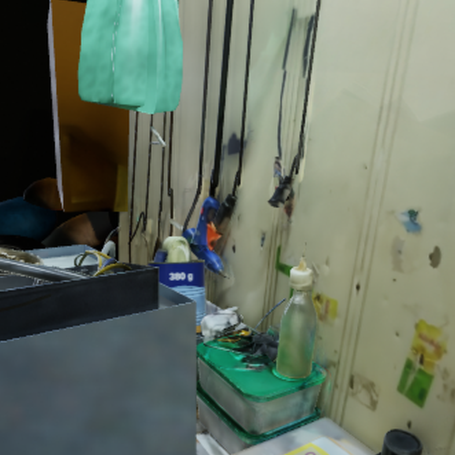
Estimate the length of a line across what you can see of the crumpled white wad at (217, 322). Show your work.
Real size: about 7.7 cm
Edge pixels: (200, 327), (243, 316)
Size in the image = sqrt((243 - 200)^2 + (327 - 316)^2) = 44 px
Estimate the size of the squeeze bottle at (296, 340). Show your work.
Real size: about 13.3 cm
Edge pixels: (292, 379), (302, 291)
Size in the image = sqrt((302 - 292)^2 + (379 - 291)^2) = 89 px
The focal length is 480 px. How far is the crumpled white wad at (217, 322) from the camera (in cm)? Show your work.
Depth = focal length * real size / size in the image = 480 * 7.7 / 44 = 84.0 cm
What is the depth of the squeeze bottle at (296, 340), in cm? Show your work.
Depth = focal length * real size / size in the image = 480 * 13.3 / 89 = 71.7 cm
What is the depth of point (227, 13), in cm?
81.6
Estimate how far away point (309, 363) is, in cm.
70.7
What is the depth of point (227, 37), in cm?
82.7
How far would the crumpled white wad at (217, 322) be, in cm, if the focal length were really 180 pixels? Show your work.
Depth = focal length * real size / size in the image = 180 * 7.7 / 44 = 31.5 cm
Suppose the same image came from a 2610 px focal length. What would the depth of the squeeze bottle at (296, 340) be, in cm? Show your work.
Depth = focal length * real size / size in the image = 2610 * 13.3 / 89 = 390.0 cm
